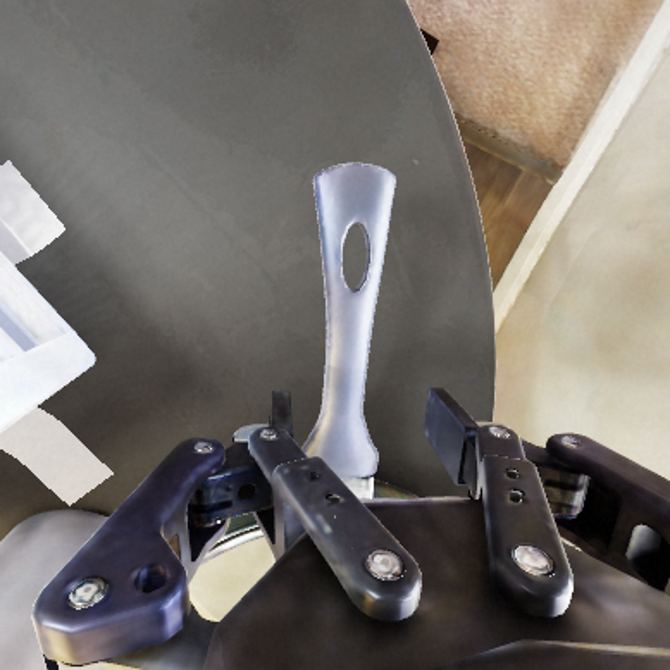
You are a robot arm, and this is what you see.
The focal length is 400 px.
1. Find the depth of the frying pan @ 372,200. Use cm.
17.0 cm or so.
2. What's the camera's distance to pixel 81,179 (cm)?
Its depth is about 24.2 cm.
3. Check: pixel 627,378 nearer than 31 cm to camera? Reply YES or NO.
NO
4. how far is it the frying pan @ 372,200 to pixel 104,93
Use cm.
Around 18.3 cm, point to point.
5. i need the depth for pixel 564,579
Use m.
Roughly 0.064 m.
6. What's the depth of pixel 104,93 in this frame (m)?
The camera is 0.234 m from pixel 104,93.
